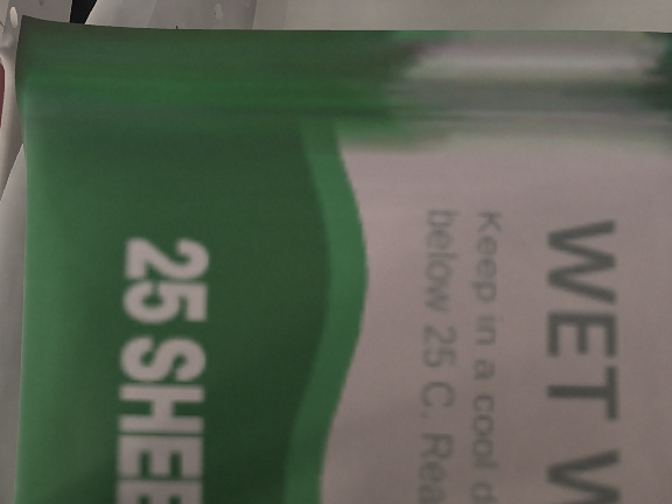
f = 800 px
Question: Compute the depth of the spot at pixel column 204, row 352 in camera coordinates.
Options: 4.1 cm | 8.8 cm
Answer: 8.8 cm

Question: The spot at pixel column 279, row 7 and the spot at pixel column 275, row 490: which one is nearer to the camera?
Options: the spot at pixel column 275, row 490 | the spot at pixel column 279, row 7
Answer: the spot at pixel column 275, row 490

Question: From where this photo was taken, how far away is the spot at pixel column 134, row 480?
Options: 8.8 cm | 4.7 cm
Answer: 8.8 cm

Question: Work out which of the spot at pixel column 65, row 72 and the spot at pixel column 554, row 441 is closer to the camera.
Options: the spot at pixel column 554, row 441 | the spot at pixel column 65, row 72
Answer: the spot at pixel column 554, row 441

